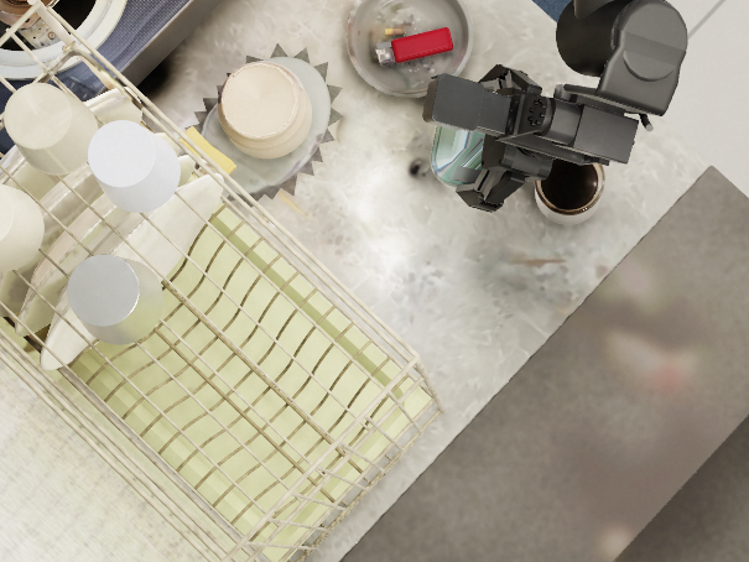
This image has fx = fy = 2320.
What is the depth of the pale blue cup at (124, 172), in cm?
190.4
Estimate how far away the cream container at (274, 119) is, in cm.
229.5
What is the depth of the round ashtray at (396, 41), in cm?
239.3
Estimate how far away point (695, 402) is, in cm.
234.0
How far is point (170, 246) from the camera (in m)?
2.153
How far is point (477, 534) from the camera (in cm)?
232.6
